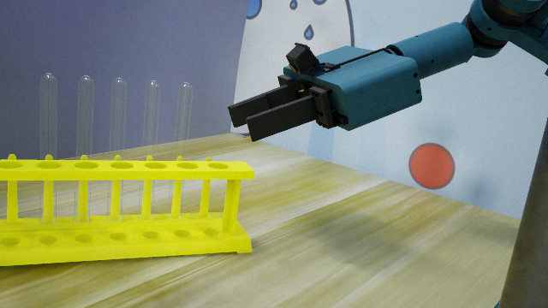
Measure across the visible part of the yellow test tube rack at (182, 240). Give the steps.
Real span ~ 22.4 cm
Edge pixels: (7, 210), (237, 210)
Apparent span = 237 - 7 = 230 px
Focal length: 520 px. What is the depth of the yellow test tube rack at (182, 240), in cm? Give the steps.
Depth = focal length * real span / apparent span = 520 * 22.4 / 230 = 50.6 cm
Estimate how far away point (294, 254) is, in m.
0.560
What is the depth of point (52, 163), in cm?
48.6
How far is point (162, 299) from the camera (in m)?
0.443
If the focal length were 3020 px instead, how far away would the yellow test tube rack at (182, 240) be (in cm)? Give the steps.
Depth = focal length * real span / apparent span = 3020 * 22.4 / 230 = 294.1 cm
